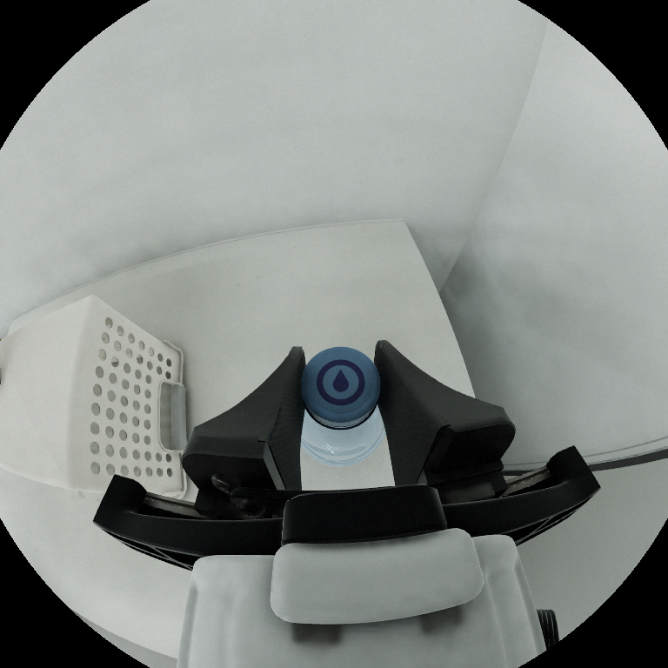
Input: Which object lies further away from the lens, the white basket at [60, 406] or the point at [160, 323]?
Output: The point at [160, 323].
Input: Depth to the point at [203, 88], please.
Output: 159 millimetres.
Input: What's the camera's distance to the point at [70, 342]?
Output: 130 millimetres.
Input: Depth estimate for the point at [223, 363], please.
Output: 278 millimetres.
